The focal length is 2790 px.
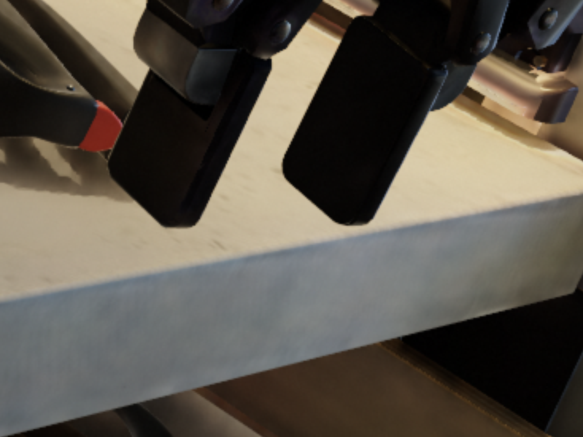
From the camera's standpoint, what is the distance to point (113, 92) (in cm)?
64.5

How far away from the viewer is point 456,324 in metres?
0.845

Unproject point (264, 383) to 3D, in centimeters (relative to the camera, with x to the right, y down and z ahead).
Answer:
(-0.8, 4.9, 83.4)

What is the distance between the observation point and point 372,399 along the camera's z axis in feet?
2.676

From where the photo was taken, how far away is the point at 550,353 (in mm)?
830

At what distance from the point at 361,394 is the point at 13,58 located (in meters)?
0.212

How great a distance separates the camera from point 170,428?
844 millimetres

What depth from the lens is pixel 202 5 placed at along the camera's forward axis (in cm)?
47.7

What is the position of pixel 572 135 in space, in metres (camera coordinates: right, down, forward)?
(0.082, -0.024, 0.821)

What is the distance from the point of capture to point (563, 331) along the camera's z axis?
0.827 m

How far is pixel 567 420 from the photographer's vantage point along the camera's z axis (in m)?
0.832

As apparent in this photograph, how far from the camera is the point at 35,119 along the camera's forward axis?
2.041 ft

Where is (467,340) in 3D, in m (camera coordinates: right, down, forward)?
(0.053, 0.037, 0.844)

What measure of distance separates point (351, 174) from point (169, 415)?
1.001ft
